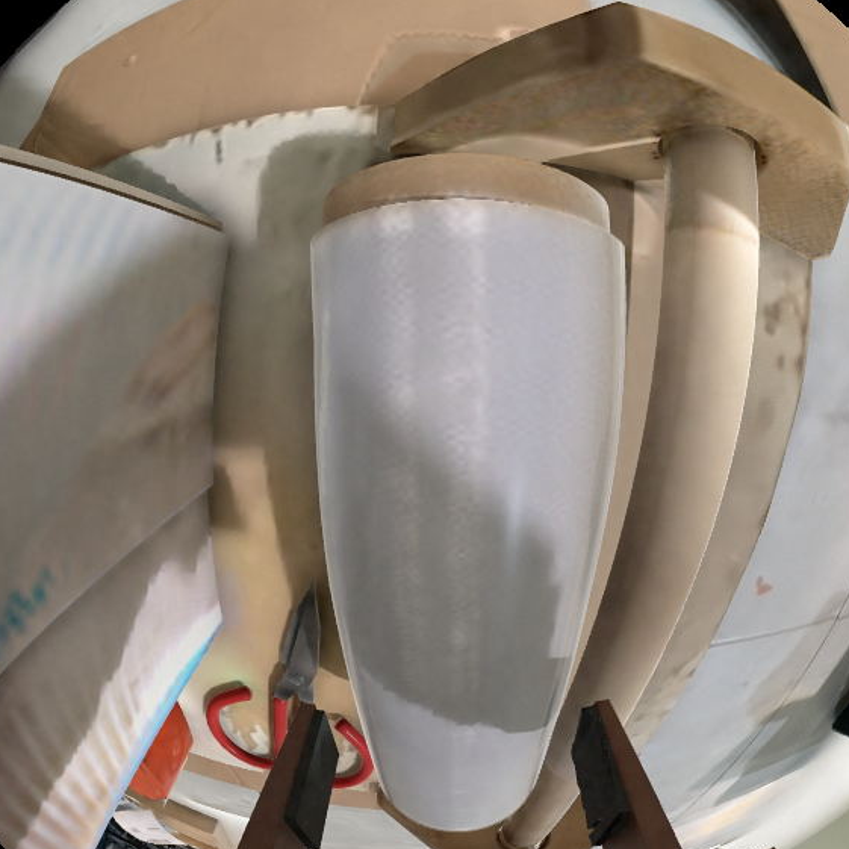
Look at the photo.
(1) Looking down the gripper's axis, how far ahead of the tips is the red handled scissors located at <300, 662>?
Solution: The red handled scissors located at <300, 662>: 6.7 centimetres.
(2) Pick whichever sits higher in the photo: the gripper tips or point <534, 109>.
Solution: Point <534, 109> is higher in the photo.
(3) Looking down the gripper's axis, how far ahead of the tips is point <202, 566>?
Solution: Point <202, 566>: 6.3 centimetres.
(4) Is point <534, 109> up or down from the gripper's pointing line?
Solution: Move the gripper up.
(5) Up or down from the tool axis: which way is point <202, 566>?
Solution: The gripper should go up.
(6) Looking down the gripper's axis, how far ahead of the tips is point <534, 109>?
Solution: Point <534, 109>: 3.2 centimetres.
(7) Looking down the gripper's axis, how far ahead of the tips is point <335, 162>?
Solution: Point <335, 162>: 7.4 centimetres.
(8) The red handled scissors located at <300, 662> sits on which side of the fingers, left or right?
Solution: Left, no doubt.
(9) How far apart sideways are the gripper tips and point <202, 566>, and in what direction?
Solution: 11.0 centimetres left.
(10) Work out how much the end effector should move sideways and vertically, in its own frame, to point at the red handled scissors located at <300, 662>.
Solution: Move 7.4 centimetres left and 4.2 centimetres down.
